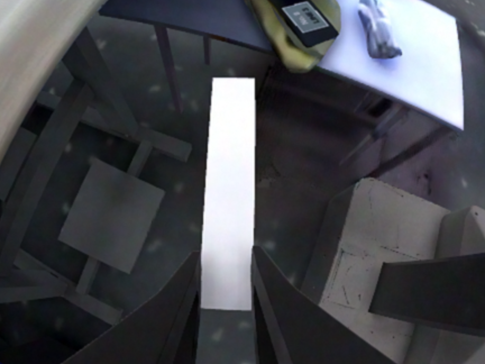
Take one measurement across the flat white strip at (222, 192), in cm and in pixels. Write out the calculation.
Actual size ~ 2.0 cm
Edges: (205, 192), (254, 194)
Apparent size = sqrt((254 - 205)**2 + (194 - 192)**2) = 49 px
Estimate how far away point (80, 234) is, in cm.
76.5
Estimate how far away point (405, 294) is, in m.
0.470
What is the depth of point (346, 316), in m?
0.578
